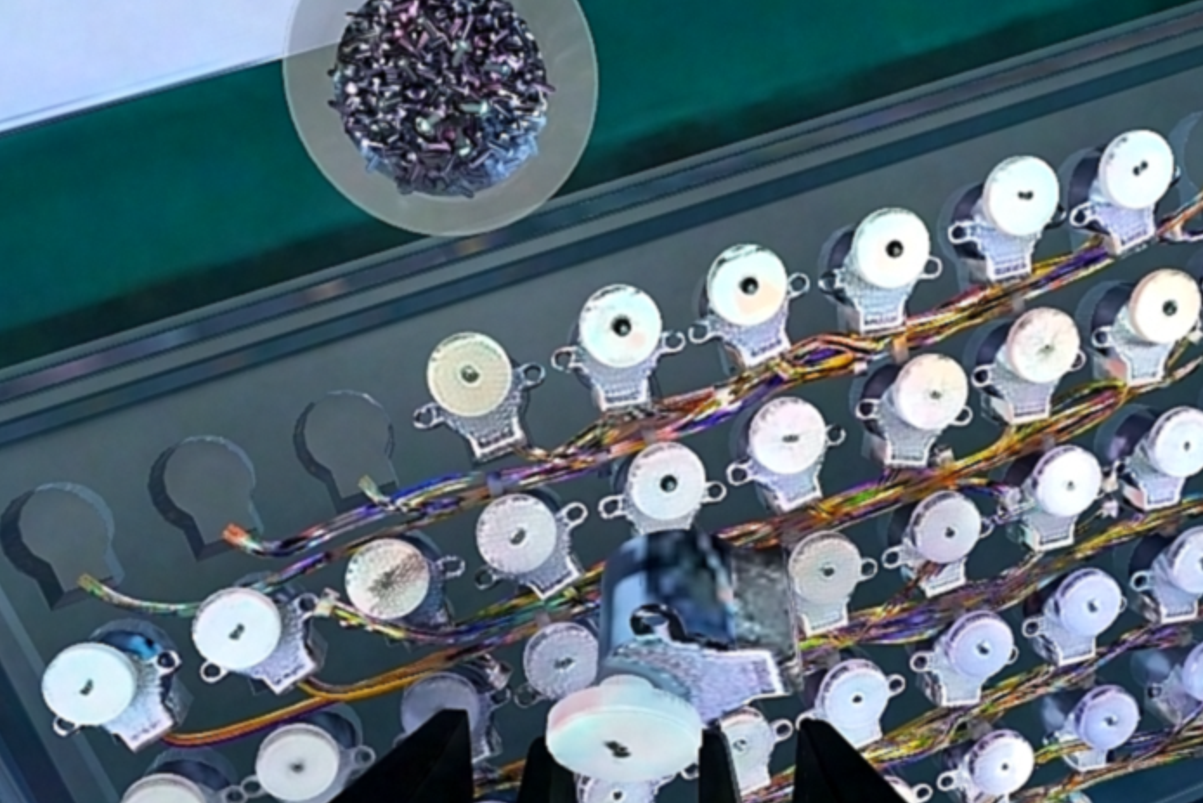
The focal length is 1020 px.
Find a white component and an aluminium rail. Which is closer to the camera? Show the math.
White component: pixel (935, 382), depth ≈ 29.2 cm
Aluminium rail: pixel (7, 37), depth ≈ 25.5 cm
Depths: 25.5 < 29.2
Closer to the camera: aluminium rail
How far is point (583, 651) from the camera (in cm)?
28.9
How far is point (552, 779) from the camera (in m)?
0.143
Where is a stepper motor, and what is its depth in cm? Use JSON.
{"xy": [607, 339], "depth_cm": 27.0}
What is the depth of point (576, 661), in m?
0.289
